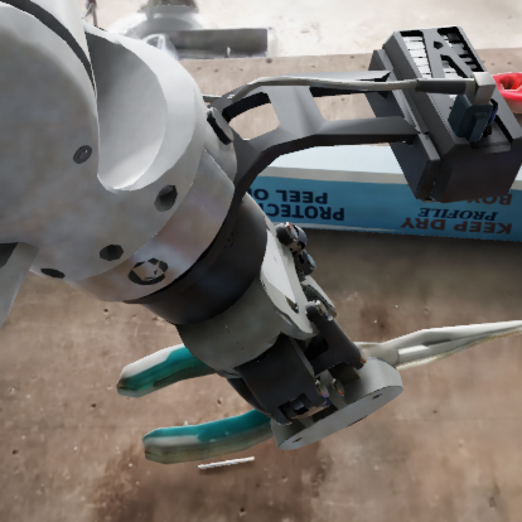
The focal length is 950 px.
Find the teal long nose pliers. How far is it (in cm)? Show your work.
Pixel: (211, 443)
Endpoints: (204, 422), (212, 458)
Size in pixels = sqrt((212 - 204)^2 + (458 - 422)^2) = 37 px
True size: about 1.7 cm
Depth = focal length * true size / size in pixels = 950 * 1.7 / 37 = 43.6 cm
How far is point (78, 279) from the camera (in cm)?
29.3
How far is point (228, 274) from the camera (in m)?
0.330
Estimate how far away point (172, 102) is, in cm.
28.5
